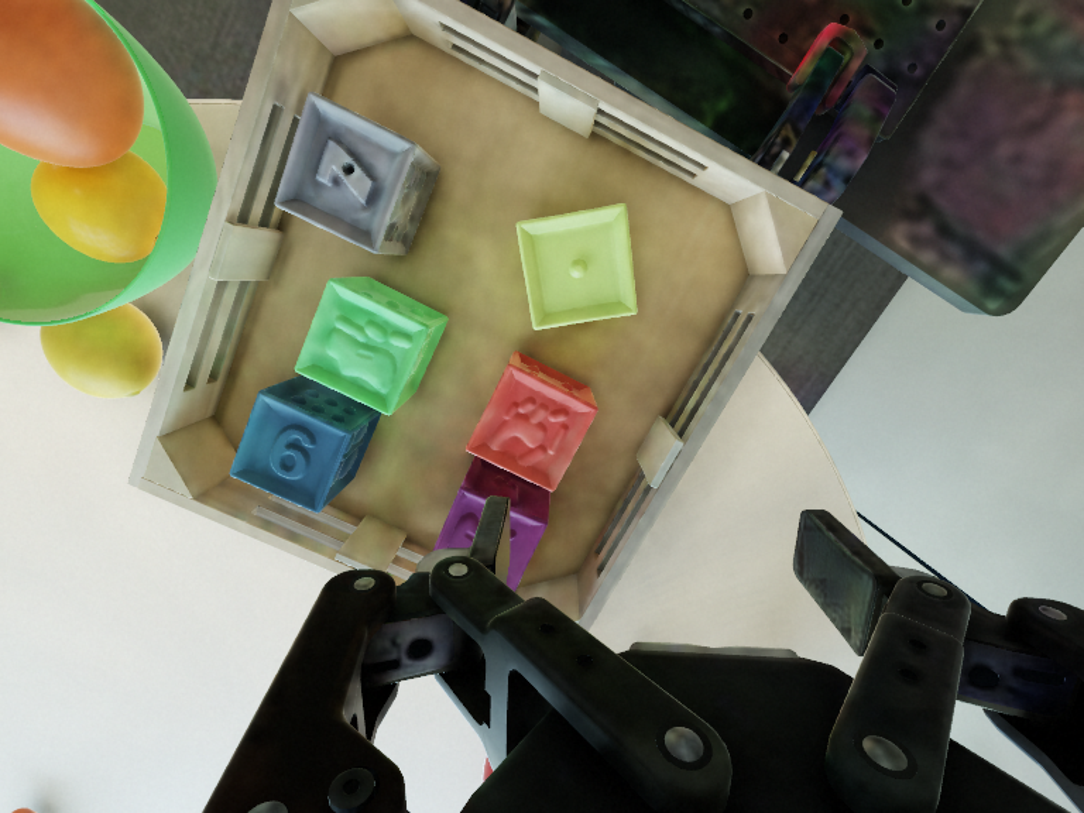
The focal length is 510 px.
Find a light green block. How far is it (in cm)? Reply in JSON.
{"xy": [573, 287], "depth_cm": 25.9}
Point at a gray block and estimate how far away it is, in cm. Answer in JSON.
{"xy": [353, 157], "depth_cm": 24.3}
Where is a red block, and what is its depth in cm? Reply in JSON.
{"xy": [531, 421], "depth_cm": 27.2}
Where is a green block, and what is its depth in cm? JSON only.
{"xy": [386, 349], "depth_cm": 26.6}
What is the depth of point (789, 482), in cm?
34.1
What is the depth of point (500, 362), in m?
0.319
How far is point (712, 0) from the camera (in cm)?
29.6
